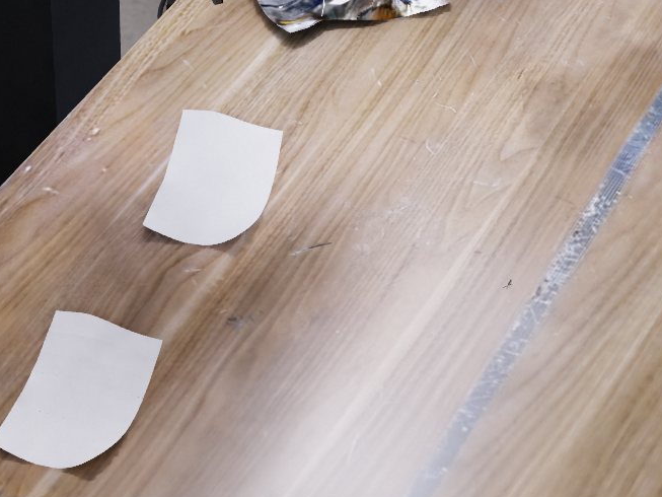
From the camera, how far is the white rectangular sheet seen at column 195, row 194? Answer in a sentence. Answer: The scene depth at the white rectangular sheet seen at column 195, row 194 is 1.98 metres.
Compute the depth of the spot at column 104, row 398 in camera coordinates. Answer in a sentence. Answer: The photo places the spot at column 104, row 398 at a depth of 1.81 metres.
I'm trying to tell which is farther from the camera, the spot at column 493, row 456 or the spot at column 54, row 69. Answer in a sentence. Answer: Between the spot at column 493, row 456 and the spot at column 54, row 69, the one lying at greater depth is the spot at column 54, row 69.
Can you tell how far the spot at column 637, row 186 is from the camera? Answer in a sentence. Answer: The spot at column 637, row 186 is at a depth of 2.02 metres.
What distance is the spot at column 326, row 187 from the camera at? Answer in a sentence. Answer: The distance from the camera to the spot at column 326, row 187 is 2.00 metres.
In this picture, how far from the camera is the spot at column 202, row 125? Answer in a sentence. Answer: Relative to the camera, the spot at column 202, row 125 sits at a depth of 2.02 metres.
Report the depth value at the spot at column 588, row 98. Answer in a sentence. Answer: The spot at column 588, row 98 is at a depth of 2.09 metres.
